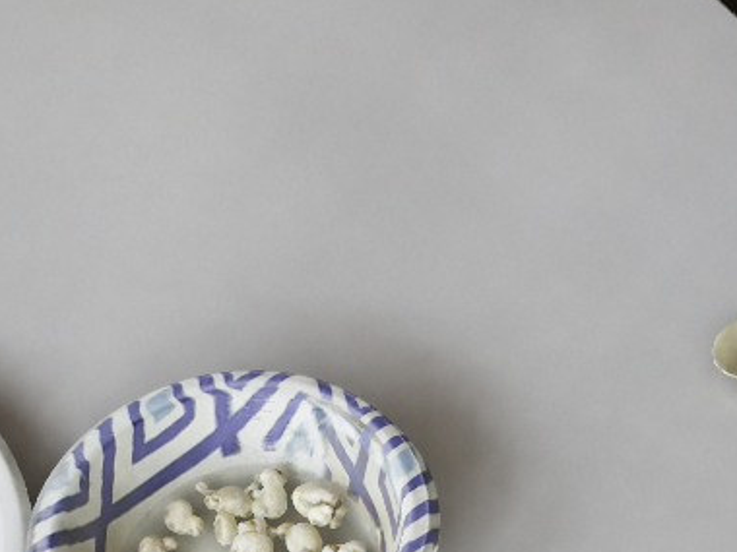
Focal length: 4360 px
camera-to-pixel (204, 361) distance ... 1.70 m.
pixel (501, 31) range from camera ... 1.78 m.
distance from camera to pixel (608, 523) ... 1.63 m.
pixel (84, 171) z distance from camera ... 1.77 m.
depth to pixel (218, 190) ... 1.75 m.
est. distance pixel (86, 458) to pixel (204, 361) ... 0.09 m.
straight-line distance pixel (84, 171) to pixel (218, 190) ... 0.06 m.
